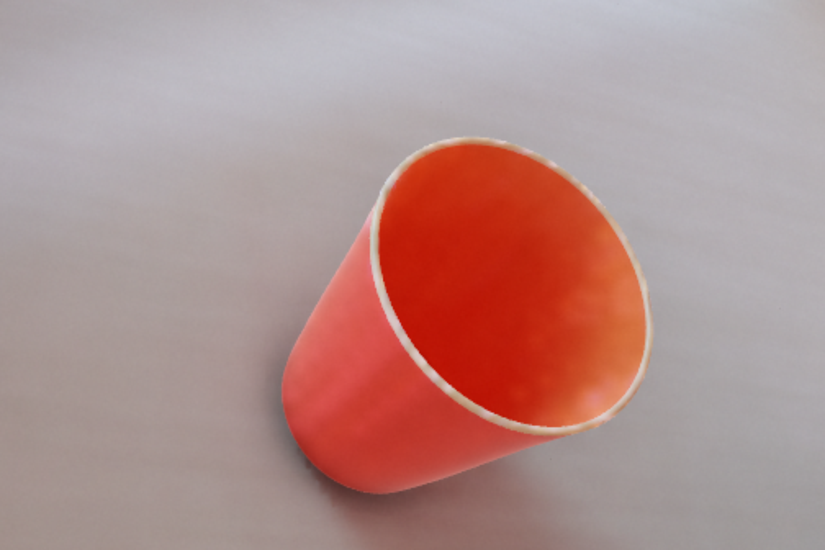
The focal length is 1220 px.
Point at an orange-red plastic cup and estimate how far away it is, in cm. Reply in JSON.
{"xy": [524, 279], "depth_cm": 32.8}
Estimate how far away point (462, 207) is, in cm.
31.7
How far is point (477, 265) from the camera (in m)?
0.333
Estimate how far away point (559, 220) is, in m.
0.314
